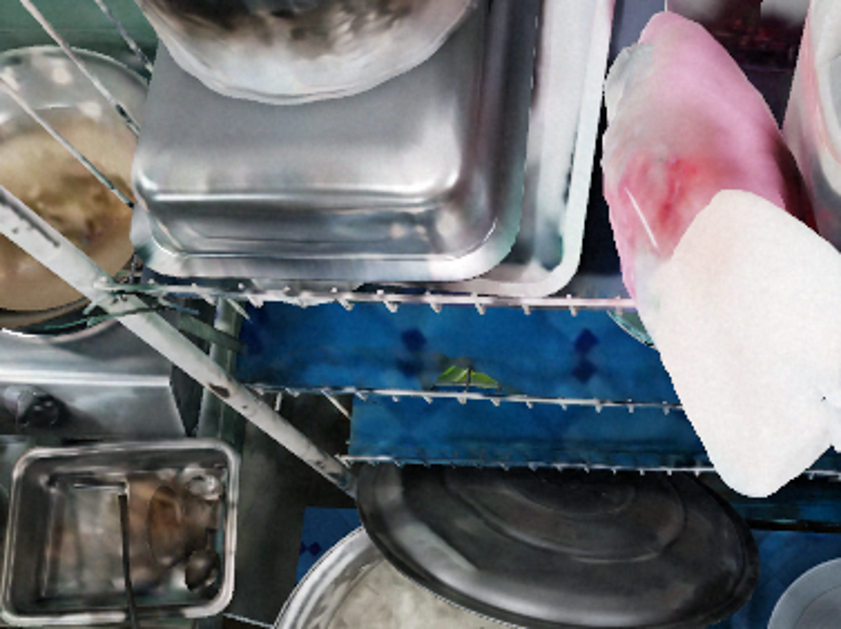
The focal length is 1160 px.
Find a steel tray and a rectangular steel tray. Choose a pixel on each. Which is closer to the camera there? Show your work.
Steel tray: pixel (43, 509), depth ≈ 127.0 cm
Rectangular steel tray: pixel (409, 184), depth ≈ 67.5 cm
Depths: 67.5 < 127.0
Closer: rectangular steel tray
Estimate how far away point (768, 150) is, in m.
0.64
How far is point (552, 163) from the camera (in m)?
0.79
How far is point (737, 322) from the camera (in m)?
0.58
